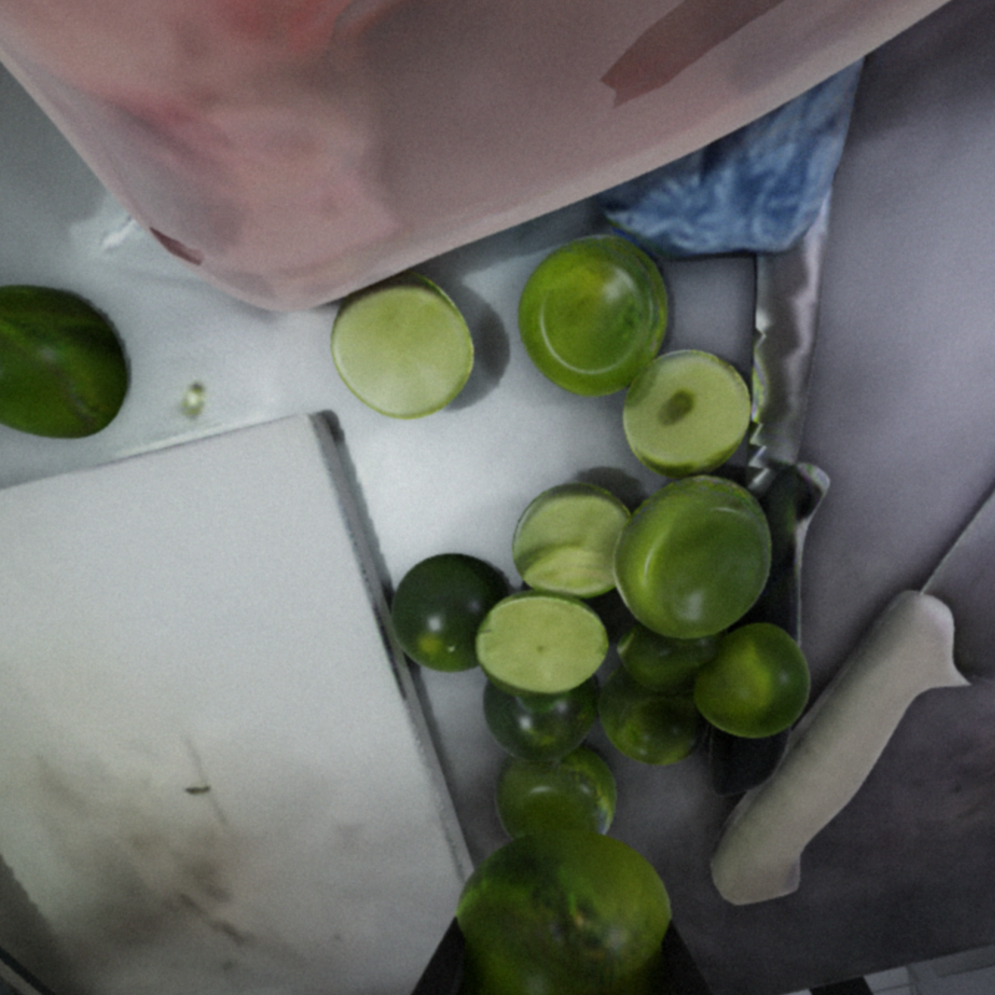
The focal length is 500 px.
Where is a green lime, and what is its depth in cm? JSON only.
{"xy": [576, 955], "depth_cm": 8.5}
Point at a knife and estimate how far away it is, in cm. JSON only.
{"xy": [836, 732], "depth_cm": 18.6}
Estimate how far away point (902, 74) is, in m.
0.161
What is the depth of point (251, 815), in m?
0.199
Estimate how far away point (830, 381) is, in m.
0.179
